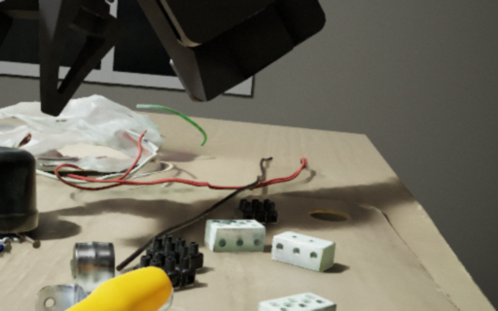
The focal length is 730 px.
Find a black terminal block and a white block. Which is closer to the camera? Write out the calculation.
Black terminal block: pixel (258, 212), depth ≈ 59.2 cm
White block: pixel (310, 253), depth ≈ 48.0 cm
Depths: 48.0 < 59.2
Closer: white block
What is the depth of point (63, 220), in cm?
54.7
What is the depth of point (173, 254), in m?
0.432
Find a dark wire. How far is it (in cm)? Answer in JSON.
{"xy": [134, 257], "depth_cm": 45.4}
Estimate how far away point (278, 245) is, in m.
0.495
